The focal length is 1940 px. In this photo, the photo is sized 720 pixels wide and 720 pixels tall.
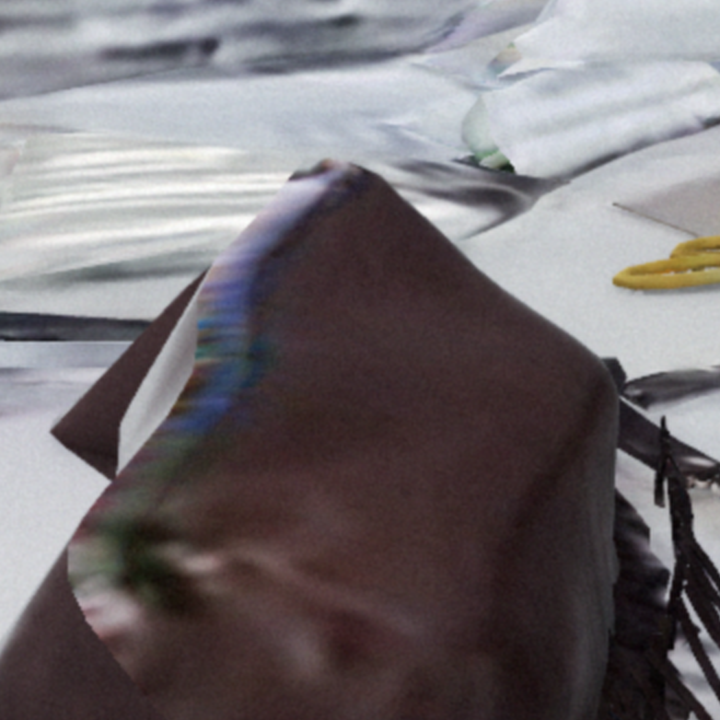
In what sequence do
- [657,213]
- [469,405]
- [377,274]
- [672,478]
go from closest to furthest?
[469,405]
[377,274]
[672,478]
[657,213]

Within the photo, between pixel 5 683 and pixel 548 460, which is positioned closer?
pixel 5 683

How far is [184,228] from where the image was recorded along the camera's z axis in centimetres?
132.9

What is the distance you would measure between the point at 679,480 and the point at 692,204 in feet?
1.489

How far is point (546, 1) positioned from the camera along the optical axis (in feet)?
5.373

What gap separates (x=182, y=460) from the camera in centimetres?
77.3

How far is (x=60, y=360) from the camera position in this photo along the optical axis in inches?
46.01

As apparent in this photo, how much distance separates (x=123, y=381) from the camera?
107.9 centimetres

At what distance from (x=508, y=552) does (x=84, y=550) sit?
0.174 metres

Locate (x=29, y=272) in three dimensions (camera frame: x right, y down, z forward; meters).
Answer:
(-0.220, -0.059, 1.310)

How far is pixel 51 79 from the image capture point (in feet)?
5.358

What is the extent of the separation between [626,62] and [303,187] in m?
0.672

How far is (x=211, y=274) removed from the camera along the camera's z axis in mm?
892

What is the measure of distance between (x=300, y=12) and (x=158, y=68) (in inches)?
5.10

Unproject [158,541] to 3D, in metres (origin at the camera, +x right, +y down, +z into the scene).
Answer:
(-0.076, 0.069, 0.743)

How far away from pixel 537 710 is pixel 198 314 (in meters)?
0.240

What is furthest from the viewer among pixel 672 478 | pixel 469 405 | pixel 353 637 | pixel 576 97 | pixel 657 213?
pixel 576 97

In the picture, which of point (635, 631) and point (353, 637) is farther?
point (635, 631)

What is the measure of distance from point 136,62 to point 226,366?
863mm

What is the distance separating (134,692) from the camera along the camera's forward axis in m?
0.717

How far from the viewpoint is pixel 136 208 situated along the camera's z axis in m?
1.363

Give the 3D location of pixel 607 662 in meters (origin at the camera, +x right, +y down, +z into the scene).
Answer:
(0.115, 0.141, 0.901)

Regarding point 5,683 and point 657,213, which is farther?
point 657,213
